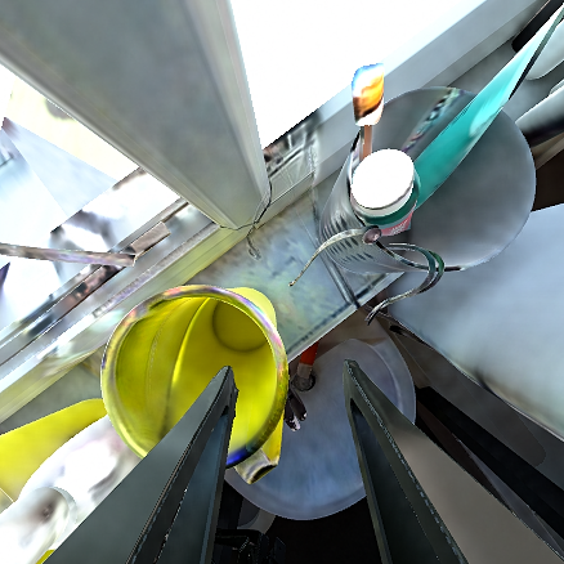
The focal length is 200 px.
(1) Which one is more in the foreground, the thin curved strips near column 429, row 254 or the toothpaste tube near column 374, row 178?
Solution: The toothpaste tube
(2) Which one is more in the foreground, the spot at column 375, row 177 or the spot at column 335, row 461?
Solution: The spot at column 375, row 177
(3) Which one is more in the foreground, the spot at column 529, row 372 or the spot at column 322, row 504?
Solution: The spot at column 529, row 372
(4) Which one is more in the foreground, the spot at column 389, row 487 or the spot at column 518, row 489?
Solution: The spot at column 389, row 487
(5) Tell me the distance from the camera to the spot at column 286, row 514.
Solution: Approx. 46.4 cm
(6) How much is the distance from the toothpaste tube near column 374, row 178 to the thin curved strips near column 429, row 254?
Solution: Approx. 6.0 cm
